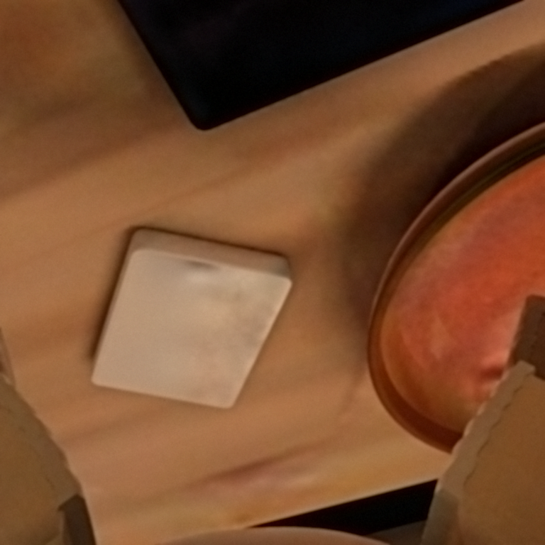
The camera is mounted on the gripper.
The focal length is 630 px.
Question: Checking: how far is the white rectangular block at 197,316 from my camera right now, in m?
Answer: 0.293 metres.

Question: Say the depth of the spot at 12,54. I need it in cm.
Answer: 22.8 centimetres.

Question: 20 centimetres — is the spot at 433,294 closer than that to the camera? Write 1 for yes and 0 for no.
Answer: 0

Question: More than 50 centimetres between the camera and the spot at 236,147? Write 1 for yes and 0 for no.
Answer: 0

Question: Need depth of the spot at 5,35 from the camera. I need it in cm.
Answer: 22.4 centimetres.

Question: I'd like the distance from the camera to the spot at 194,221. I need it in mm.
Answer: 280 millimetres.

